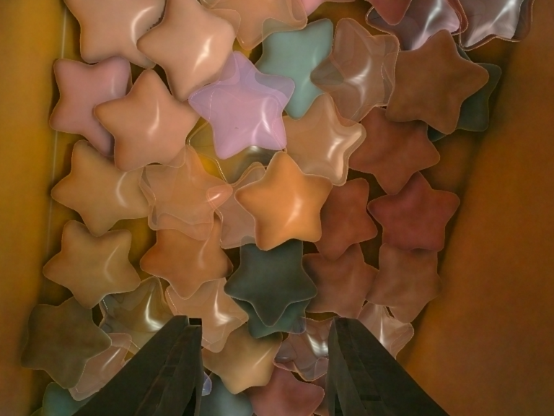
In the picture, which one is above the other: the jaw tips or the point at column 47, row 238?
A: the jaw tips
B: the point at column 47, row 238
B: the point at column 47, row 238
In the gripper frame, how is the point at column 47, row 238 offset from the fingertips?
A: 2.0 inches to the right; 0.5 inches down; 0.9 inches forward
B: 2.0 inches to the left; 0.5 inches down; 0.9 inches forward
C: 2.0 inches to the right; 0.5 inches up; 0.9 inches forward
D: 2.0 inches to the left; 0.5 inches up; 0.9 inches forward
D: 2.0 inches to the left; 0.5 inches up; 0.9 inches forward
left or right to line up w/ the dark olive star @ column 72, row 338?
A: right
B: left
B: left
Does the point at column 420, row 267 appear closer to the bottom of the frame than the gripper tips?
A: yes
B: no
B: no
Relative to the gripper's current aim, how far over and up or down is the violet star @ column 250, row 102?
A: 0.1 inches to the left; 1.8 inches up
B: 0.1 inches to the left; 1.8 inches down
A: 0.1 inches to the left; 1.8 inches up
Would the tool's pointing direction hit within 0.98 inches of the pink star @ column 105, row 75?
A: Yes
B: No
B: No
